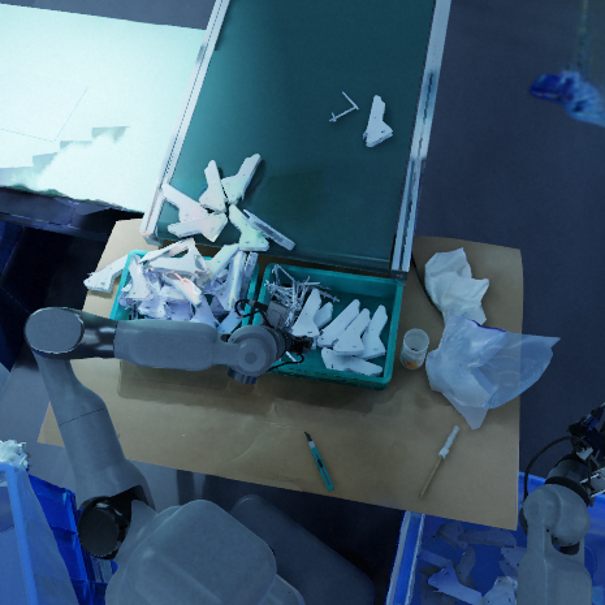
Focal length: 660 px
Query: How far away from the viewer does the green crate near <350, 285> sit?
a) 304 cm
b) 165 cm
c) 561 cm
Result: b
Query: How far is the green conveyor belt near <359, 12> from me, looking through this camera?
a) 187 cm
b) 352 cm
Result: a
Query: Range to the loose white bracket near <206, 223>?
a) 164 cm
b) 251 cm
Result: a
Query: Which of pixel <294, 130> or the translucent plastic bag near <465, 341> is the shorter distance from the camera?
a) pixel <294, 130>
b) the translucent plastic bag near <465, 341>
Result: b
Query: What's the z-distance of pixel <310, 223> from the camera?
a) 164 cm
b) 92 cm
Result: a
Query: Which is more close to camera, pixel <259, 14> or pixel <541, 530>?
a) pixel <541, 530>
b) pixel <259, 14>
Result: a
